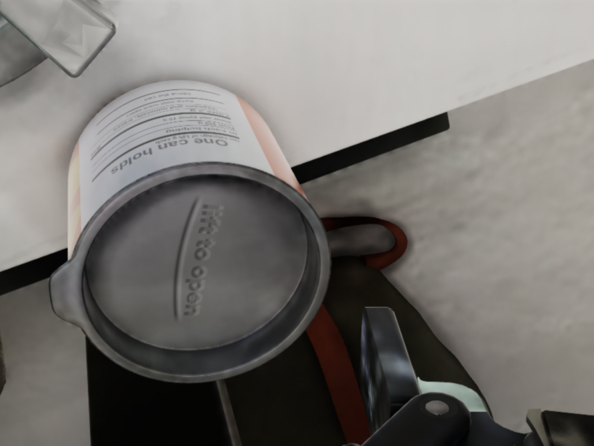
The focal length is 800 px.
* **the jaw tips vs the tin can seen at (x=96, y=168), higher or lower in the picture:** lower
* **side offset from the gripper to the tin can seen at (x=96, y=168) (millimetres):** 23 left
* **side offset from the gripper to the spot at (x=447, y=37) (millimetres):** 75 right
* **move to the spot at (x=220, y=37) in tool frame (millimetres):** 7 right / 61 up / 52 forward
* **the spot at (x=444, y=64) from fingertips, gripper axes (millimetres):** 75 right / 50 up / 65 forward
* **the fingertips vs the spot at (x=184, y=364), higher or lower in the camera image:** higher
